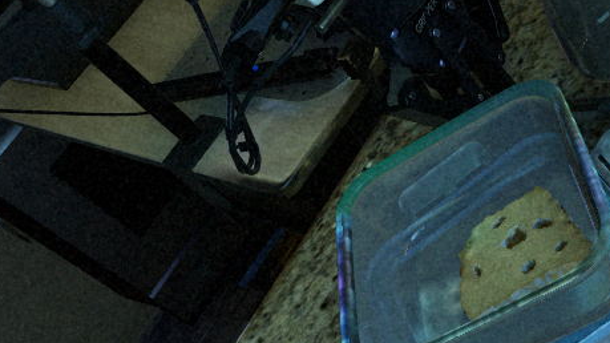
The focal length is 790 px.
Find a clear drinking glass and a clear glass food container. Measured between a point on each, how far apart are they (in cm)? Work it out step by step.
Clear drinking glass: at (592, 4), depth ≈ 48.9 cm
Clear glass food container: at (398, 289), depth ≈ 50.7 cm
Offset in the image plane ≈ 21.4 cm
Depth offset = 50.7 − 48.9 = 1.8 cm
Straight-line distance = √(offset in the image plane² + depth offset²) = √(21.4² + 1.8²) = 21.5 cm
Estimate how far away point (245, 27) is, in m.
0.51
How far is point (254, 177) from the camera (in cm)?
91.4
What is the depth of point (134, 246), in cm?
211.8
